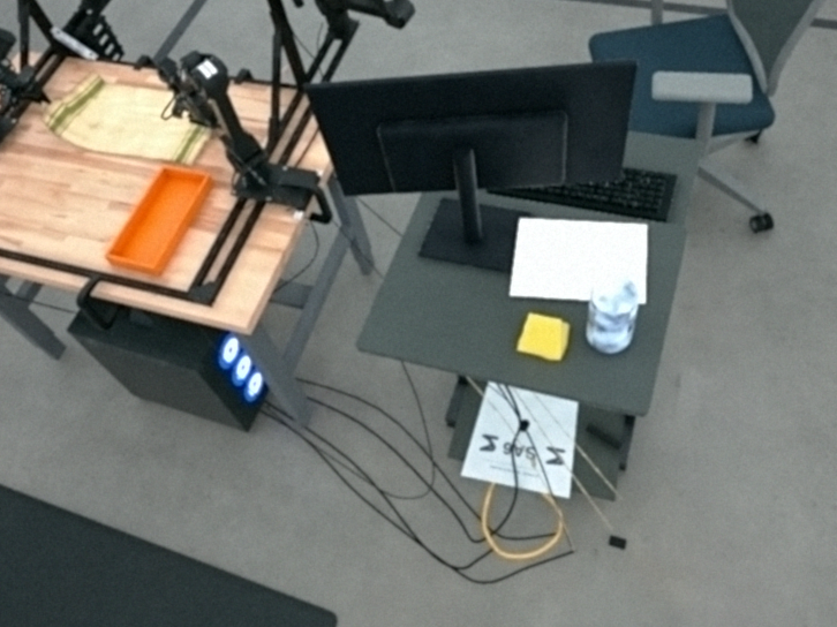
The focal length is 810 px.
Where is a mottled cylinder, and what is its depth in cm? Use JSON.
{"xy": [610, 310], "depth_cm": 150.2}
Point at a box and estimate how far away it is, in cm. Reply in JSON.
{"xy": [165, 228], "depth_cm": 215.2}
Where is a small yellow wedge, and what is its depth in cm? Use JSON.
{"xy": [545, 339], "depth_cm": 160.8}
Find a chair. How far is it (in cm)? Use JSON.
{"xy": [696, 82], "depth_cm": 223.4}
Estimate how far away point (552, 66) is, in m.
1.431
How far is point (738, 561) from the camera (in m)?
2.267
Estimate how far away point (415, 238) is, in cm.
185.8
